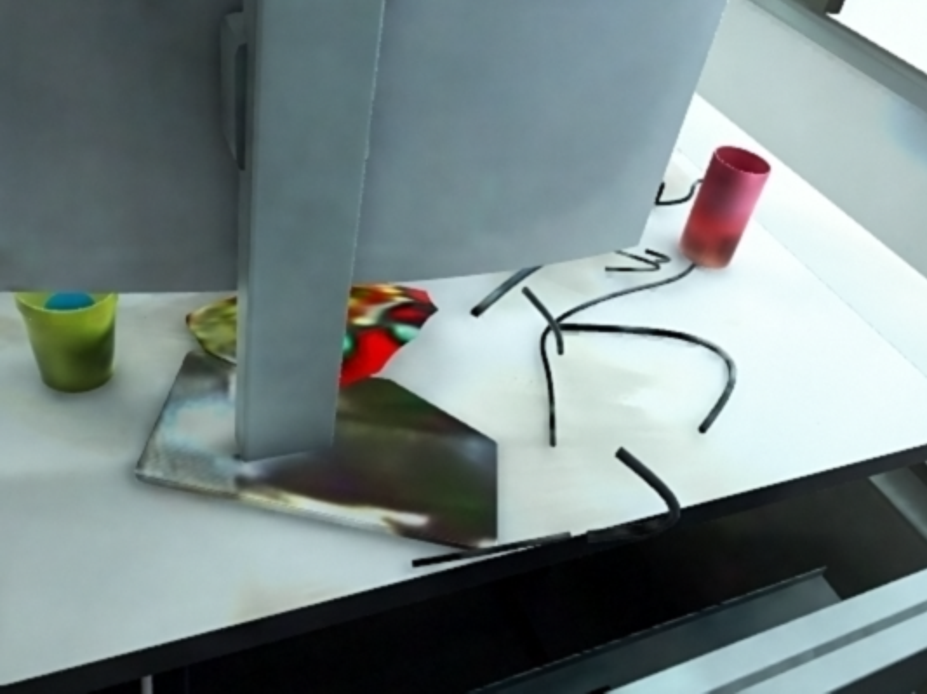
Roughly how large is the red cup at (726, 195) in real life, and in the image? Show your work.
True span ≈ 13.2 cm
Edges: (696, 264), (747, 149)
Apparent span = sqrt((747 - 696)^2 + (264 - 149)^2) = 126 px
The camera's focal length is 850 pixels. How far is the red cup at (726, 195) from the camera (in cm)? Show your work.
Depth = focal length * true span / apparent span = 850 * 13.2 / 126 = 89.0 cm
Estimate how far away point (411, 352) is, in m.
0.694
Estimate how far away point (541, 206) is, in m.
0.582
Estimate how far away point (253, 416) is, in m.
0.533
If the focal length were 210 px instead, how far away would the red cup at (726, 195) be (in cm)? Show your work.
Depth = focal length * true span / apparent span = 210 * 13.2 / 126 = 22.0 cm
